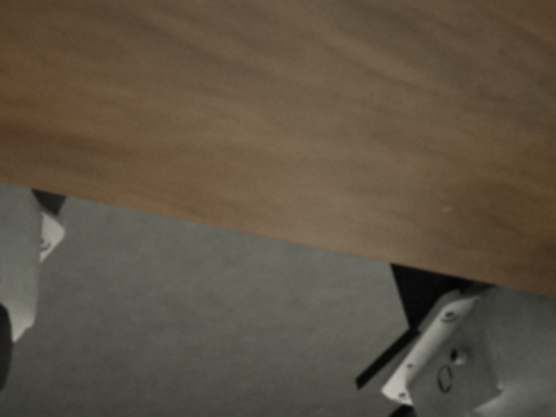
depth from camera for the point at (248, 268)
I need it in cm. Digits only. 179.0
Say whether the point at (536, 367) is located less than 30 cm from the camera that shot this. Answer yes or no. no
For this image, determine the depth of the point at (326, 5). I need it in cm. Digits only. 38.2
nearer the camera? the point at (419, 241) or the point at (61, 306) point at (419, 241)
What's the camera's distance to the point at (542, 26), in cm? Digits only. 41.2
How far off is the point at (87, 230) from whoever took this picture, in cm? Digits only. 161.8
